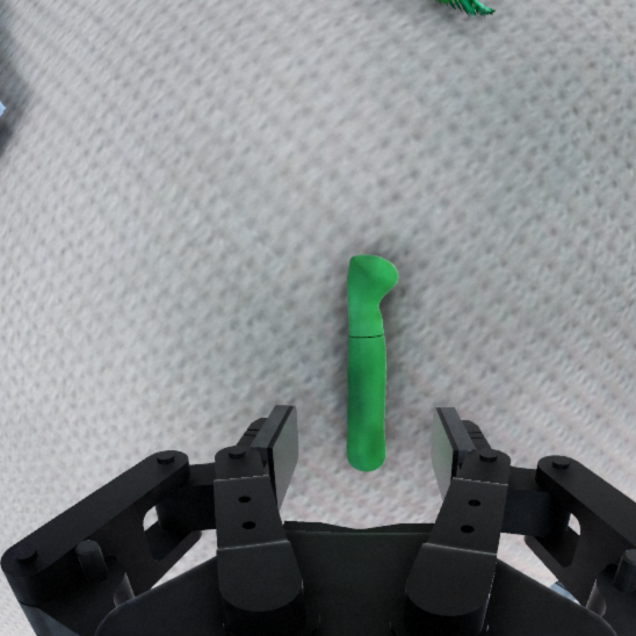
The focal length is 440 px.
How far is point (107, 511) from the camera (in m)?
0.077
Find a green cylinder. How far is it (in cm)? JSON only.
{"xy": [369, 410], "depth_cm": 15.6}
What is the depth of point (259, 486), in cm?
8.5
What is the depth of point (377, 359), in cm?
15.3
